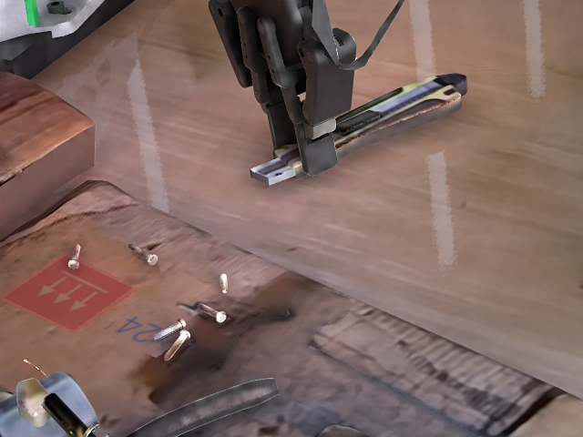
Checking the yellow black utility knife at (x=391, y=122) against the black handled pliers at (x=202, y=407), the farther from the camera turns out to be the yellow black utility knife.
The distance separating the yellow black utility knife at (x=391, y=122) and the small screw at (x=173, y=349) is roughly 247 millimetres.
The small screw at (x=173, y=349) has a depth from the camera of 1015 millimetres.
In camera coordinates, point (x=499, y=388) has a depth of 958 millimetres.
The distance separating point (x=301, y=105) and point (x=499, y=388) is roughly 253 millimetres.
